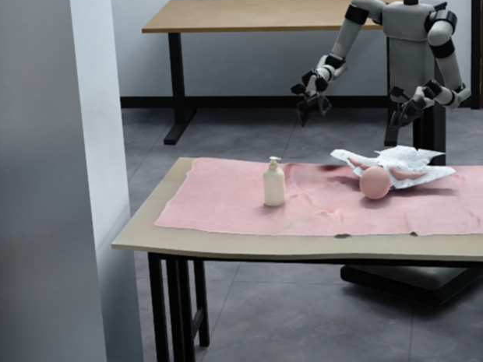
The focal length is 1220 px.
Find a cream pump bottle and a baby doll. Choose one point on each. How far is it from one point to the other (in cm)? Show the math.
Cream pump bottle: at (270, 175), depth ≈ 425.6 cm
Baby doll: at (389, 162), depth ≈ 436.3 cm
Offset in the image plane ≈ 43.5 cm
Depth offset = 436.3 - 425.6 = 10.7 cm
Straight-line distance = √(offset in the image plane² + depth offset²) = √(43.5² + 10.7²) = 44.8 cm
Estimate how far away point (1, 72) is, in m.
4.403
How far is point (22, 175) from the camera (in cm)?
452.4
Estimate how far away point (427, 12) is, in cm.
478.9
